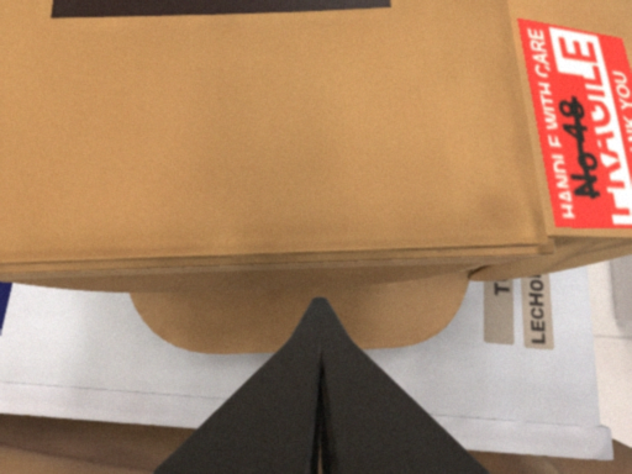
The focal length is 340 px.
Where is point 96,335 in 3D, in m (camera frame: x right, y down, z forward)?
(-0.158, 0.071, 0.244)

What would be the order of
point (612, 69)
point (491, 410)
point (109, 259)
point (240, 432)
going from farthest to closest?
point (491, 410) > point (612, 69) > point (109, 259) > point (240, 432)

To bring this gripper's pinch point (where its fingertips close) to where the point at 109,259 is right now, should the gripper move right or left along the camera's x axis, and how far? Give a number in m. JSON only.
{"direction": "left", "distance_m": 0.067}

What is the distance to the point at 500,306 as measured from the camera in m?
0.24

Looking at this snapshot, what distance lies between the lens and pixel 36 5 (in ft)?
0.41

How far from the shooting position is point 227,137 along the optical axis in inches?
4.54

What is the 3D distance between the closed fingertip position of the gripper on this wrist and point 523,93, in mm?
103

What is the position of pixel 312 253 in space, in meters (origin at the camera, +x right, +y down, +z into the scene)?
(-0.001, 0.005, 0.108)

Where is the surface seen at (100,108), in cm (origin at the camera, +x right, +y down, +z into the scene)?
(-7.5, -4.5, 11.7)

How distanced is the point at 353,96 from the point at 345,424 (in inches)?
4.06

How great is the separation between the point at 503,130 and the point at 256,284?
0.11 m

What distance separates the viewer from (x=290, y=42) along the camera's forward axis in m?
0.12

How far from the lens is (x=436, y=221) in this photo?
0.355ft

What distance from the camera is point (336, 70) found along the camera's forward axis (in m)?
0.12

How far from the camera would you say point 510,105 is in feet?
0.38

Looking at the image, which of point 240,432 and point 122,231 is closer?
point 240,432

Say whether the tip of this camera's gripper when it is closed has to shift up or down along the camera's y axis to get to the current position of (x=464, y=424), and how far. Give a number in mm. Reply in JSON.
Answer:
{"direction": "down", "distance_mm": 101}

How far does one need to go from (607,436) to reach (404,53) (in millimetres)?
279

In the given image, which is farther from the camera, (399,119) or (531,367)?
(531,367)

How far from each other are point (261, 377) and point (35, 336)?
269 millimetres

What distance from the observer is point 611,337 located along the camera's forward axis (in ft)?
3.53

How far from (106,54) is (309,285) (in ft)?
0.39

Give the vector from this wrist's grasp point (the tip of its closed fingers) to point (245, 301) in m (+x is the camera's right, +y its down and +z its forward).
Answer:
(-0.042, 0.011, 0.076)

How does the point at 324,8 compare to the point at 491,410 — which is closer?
the point at 324,8

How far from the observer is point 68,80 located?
0.391ft

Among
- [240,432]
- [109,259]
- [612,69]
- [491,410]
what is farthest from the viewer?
[491,410]

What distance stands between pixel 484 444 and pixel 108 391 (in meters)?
0.26
